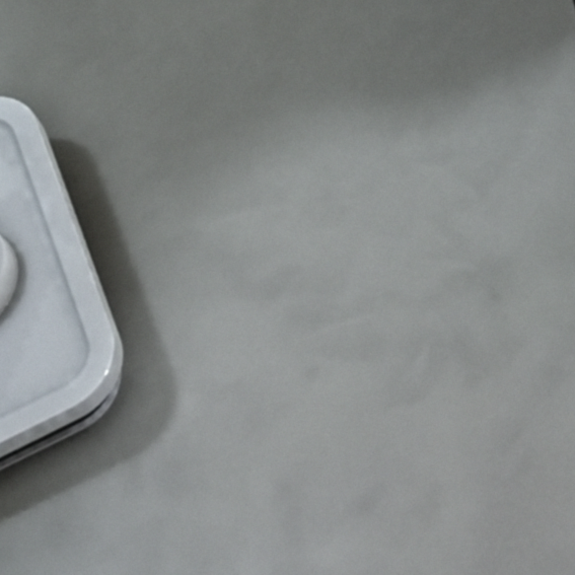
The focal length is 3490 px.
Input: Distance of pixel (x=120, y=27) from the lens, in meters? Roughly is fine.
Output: 1.5
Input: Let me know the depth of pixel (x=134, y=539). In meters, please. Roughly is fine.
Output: 1.3
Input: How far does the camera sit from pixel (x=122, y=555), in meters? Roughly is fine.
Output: 1.3
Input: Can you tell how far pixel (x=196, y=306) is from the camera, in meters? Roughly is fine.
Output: 1.4
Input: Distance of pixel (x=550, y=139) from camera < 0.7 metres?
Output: no
